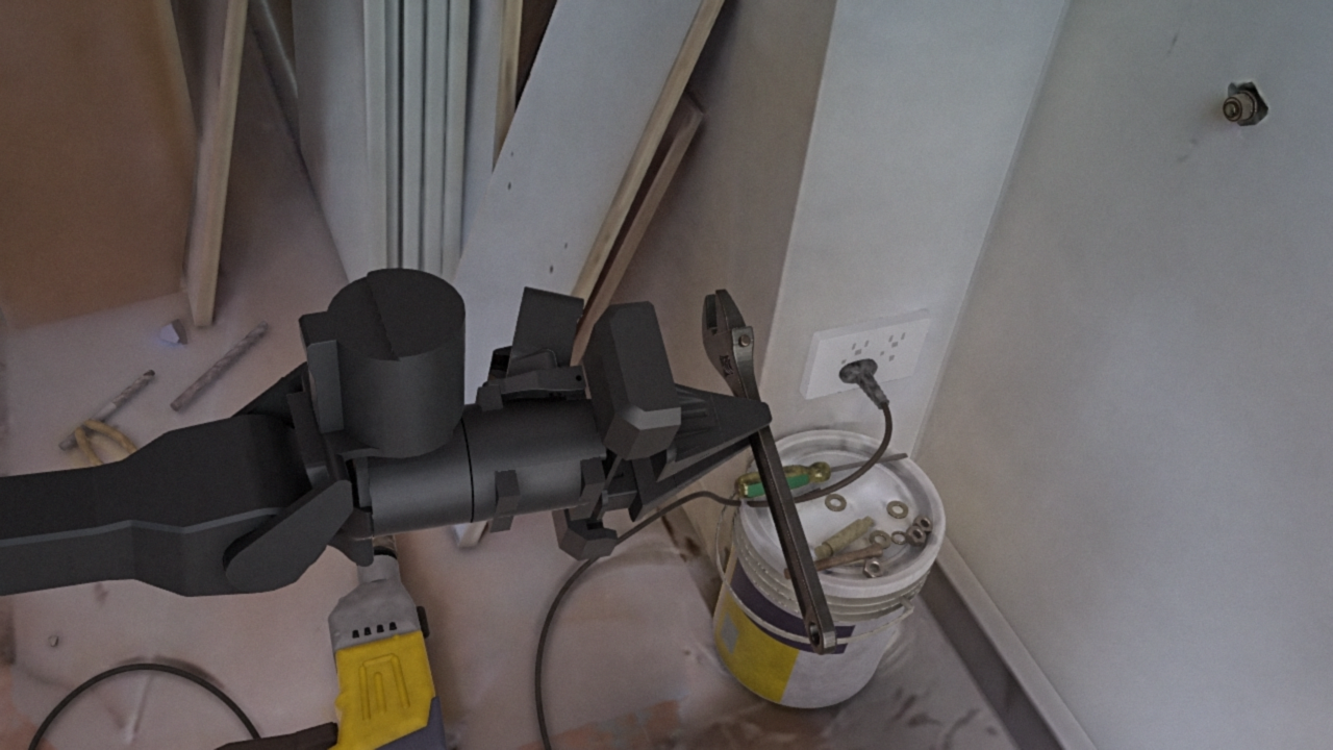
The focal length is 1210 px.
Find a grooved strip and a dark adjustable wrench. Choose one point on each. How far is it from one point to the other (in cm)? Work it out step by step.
Grooved strip: pixel (413, 57), depth ≈ 126.3 cm
Dark adjustable wrench: pixel (777, 505), depth ≈ 60.8 cm
Gap across the image ≈ 50.9 cm
Depth gap = 126.3 − 60.8 = 65.5 cm
Straight-line distance = √(gap across the image² + depth gap²) = √(50.9² + 65.5²) = 83.0 cm
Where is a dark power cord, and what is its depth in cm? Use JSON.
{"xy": [851, 375], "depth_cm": 106.6}
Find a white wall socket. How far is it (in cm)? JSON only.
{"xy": [831, 354], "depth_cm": 105.0}
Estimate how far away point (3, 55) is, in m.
1.219
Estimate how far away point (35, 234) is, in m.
1.365
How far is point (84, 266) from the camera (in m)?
1.419
